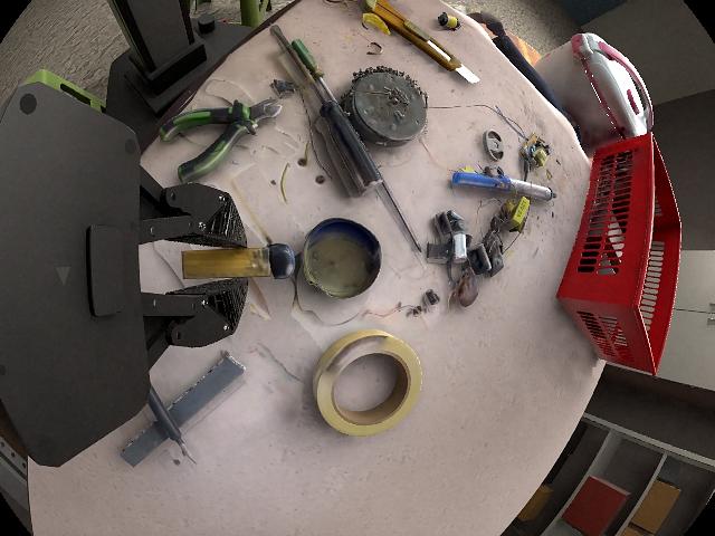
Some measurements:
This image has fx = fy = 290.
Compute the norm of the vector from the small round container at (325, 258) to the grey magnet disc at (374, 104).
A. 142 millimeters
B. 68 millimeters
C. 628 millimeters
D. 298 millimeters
A. 142 millimeters
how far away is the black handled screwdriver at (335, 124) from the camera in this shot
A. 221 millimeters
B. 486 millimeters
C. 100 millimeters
A. 221 millimeters
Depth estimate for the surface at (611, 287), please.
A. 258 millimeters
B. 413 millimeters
A. 258 millimeters
